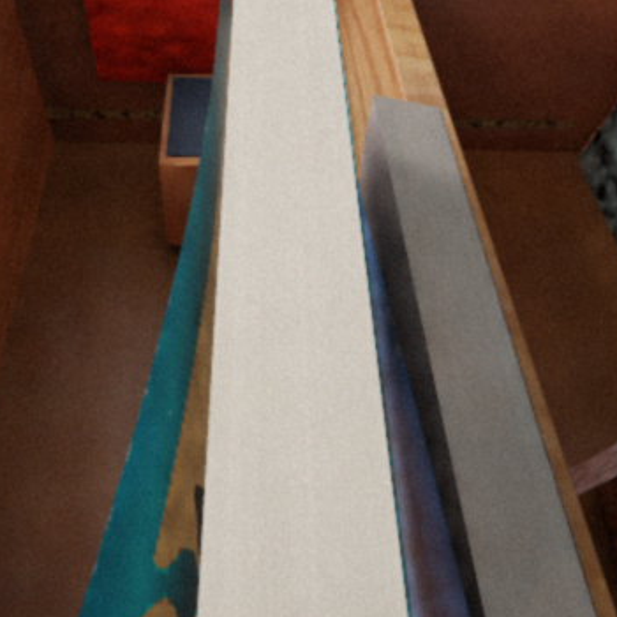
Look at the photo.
How far does the camera sit from the paperback book @ x=240, y=446, in m? Return JSON.
Answer:
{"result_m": 0.102}
What distance separates the spot at x=94, y=177 from the camera, in m? Return JSON.
Answer:
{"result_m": 0.626}
Judging by depth only, is the spot at x=39, y=240 nearer to the viewer than the spot at x=372, y=69? Return JSON.
Answer:
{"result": false}
The spot at x=538, y=16 vs the spot at x=543, y=535: is the first one farther from the camera? Return JSON.
Answer:
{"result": true}
